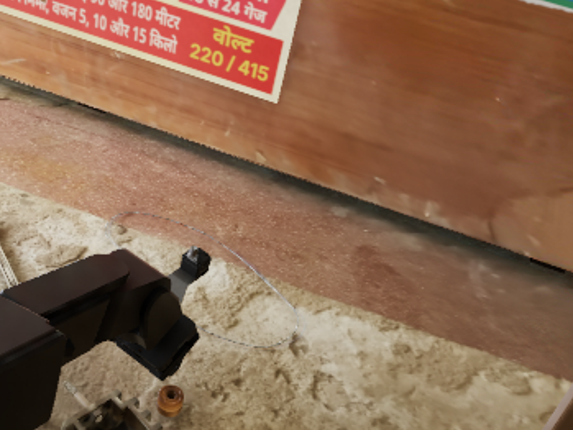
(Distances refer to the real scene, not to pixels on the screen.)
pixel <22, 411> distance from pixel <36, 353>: 0.047 m.
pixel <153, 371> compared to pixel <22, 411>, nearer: Pixel <22, 411>.
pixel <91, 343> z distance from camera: 0.728 m.
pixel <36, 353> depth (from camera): 0.575 m.
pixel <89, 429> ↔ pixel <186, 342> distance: 0.193 m.
